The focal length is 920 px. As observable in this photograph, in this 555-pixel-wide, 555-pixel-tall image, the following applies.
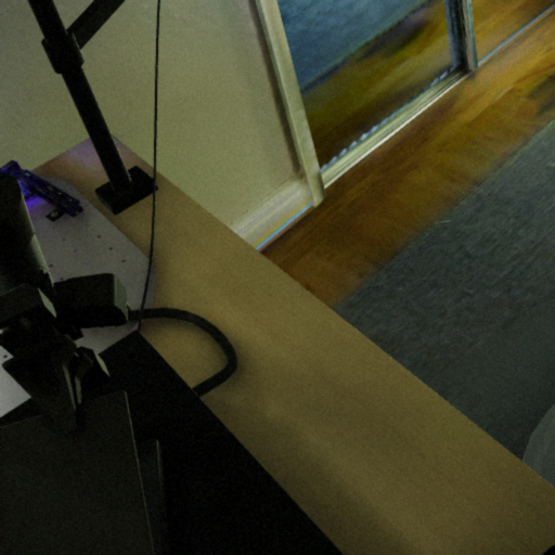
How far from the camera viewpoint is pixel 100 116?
1.237 metres

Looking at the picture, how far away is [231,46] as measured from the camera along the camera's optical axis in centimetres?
237.4

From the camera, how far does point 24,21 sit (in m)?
1.966

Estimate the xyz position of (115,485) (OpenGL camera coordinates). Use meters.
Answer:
(-0.130, -0.167, -0.737)

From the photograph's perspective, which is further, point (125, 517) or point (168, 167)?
point (168, 167)

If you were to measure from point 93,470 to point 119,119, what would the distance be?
1.593 meters

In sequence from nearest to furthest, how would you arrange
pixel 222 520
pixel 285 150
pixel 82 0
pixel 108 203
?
pixel 222 520 → pixel 108 203 → pixel 82 0 → pixel 285 150

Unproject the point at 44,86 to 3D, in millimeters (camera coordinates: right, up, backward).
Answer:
(-521, 429, -2057)

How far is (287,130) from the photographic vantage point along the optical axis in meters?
2.628

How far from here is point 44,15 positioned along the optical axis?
3.707ft

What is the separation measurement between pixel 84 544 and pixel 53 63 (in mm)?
674

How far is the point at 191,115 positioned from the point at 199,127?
0.047 m

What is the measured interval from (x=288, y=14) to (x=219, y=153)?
17.32 inches

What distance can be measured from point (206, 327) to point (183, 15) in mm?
1371

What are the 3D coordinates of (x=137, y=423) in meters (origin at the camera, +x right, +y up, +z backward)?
(-0.135, -0.140, -0.882)

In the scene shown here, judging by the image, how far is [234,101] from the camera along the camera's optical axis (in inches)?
96.53

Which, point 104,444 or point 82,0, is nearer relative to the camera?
point 104,444

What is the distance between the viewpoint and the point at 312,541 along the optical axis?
74.2 cm

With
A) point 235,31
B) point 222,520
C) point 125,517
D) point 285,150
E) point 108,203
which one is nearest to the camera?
point 125,517

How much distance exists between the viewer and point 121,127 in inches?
88.14

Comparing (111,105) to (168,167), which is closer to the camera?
(111,105)

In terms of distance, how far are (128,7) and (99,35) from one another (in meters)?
0.098

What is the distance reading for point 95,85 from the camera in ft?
7.038
